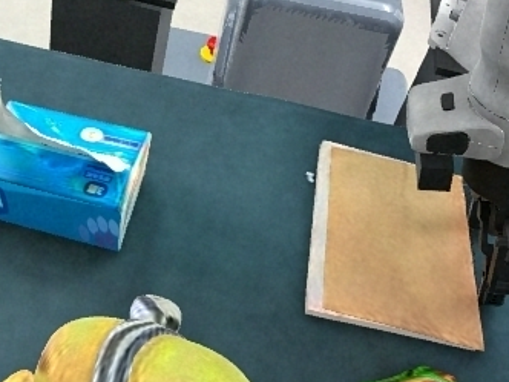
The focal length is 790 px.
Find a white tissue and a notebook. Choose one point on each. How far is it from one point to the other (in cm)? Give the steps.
White tissue: pixel (9, 120), depth ≈ 67.7 cm
Notebook: pixel (364, 279), depth ≈ 70.2 cm
Offset across the image ≈ 34.2 cm
Depth offset = 70.2 - 67.7 = 2.5 cm
Total distance = sqrt(offset across the image^2 + depth offset^2) = sqrt(34.2^2 + 2.5^2) = 34.3 cm
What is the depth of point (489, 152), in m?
0.60
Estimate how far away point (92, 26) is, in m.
1.01
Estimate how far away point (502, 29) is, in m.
0.55
